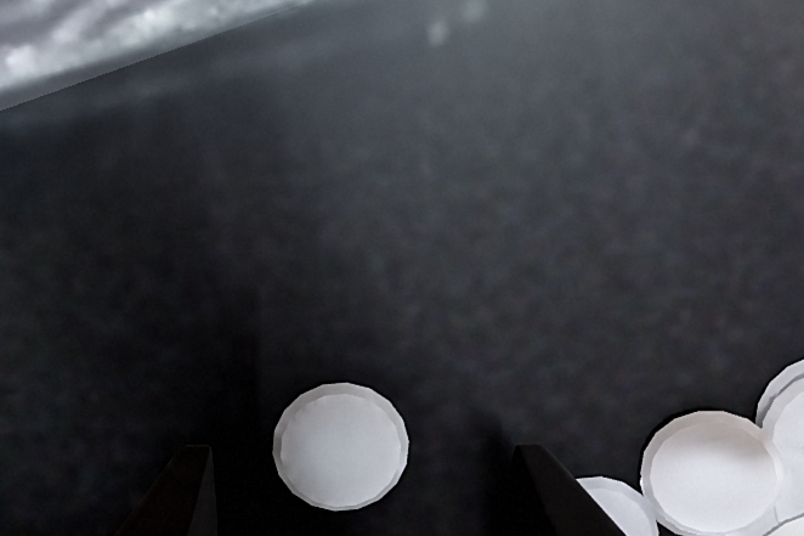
Query: How far does the white disc near [316, 441] lie from the point of view of this shot in millimetres? Answer in JSON.
Result: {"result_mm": 129}
Query: How far should the jaws open to grab the white disc near [316, 441] in millimetres? Answer in JSON.
Result: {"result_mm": 16}
